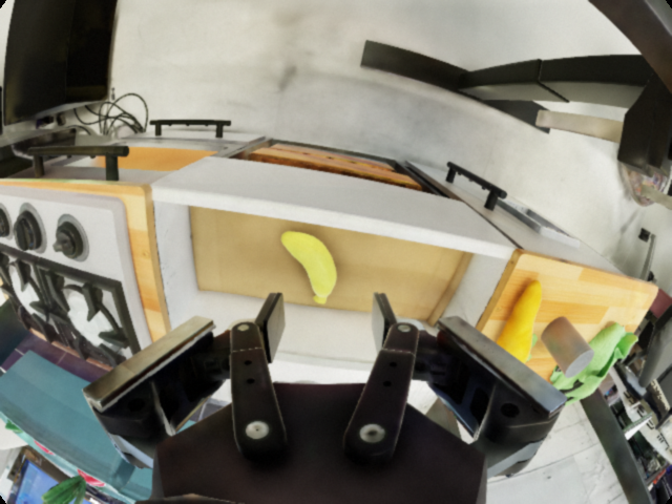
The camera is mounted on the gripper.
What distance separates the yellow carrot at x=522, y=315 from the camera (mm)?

I'd estimate 227 mm.

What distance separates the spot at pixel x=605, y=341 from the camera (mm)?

I'd estimate 263 mm.

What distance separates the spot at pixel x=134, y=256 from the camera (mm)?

I'd estimate 217 mm.

